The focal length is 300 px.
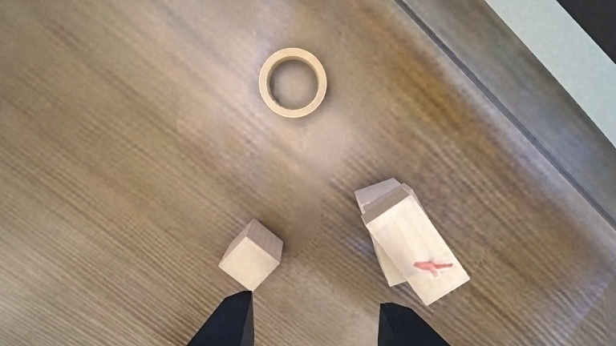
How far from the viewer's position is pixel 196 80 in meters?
0.196

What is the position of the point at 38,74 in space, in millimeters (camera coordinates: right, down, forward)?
(-176, -64, 195)

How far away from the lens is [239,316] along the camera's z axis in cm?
10.6

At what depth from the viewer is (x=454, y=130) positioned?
20.5 centimetres

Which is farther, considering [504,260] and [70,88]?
[504,260]

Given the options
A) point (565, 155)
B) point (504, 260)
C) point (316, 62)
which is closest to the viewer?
point (316, 62)

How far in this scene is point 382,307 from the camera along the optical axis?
0.119 m

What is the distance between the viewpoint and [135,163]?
20.9 cm

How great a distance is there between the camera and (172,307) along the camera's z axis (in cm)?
23.5

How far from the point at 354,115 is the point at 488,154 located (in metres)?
0.098

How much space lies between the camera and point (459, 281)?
164mm

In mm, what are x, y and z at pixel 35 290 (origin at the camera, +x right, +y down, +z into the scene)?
(-210, 91, 231)

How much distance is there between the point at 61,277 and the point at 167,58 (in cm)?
18.6

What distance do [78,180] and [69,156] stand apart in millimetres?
18

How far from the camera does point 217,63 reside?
0.637 feet

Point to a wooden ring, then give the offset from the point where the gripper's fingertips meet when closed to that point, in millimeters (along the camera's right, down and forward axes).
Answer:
[265, 94], offset (-29, -108, 57)

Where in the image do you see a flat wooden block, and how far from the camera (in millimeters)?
[407, 249], 160 millimeters

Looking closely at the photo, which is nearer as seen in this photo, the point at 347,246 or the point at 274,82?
the point at 274,82

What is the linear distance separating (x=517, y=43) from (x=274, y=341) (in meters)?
0.274
